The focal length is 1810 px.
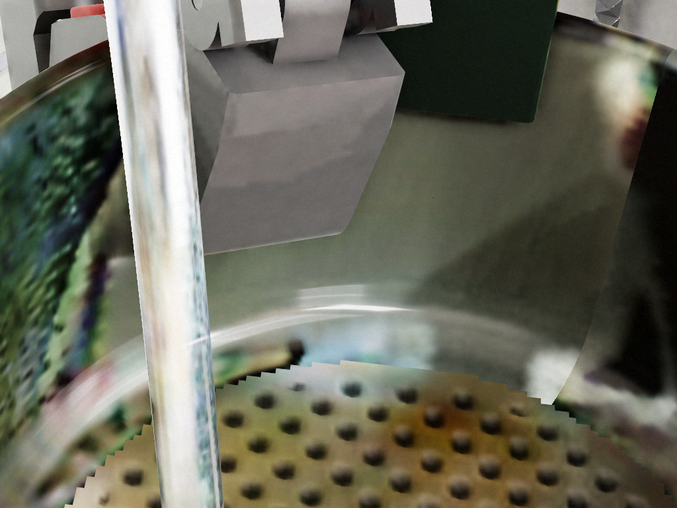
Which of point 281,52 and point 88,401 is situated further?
point 88,401

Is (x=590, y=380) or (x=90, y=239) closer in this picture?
(x=90, y=239)

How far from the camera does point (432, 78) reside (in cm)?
39.2

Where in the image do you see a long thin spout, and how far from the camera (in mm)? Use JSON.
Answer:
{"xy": [168, 145], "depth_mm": 213}

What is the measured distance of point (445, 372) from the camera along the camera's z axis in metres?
0.433

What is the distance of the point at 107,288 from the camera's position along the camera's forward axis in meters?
0.404

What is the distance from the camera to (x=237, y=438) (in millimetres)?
414

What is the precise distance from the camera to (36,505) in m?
0.395

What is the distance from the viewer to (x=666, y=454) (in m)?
0.420

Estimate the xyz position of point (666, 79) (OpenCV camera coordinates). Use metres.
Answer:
(0.069, -0.037, 0.382)

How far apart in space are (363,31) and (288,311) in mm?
101

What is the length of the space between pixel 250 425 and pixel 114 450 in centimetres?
3.2

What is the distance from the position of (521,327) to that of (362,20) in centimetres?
11.2

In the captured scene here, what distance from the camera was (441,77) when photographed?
0.392 meters

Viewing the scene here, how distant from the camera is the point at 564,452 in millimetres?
419

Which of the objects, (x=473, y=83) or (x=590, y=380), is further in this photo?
(x=590, y=380)

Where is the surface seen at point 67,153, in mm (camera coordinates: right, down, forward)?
(-56, -21, 371)

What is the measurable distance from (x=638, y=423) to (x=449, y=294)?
0.055 m
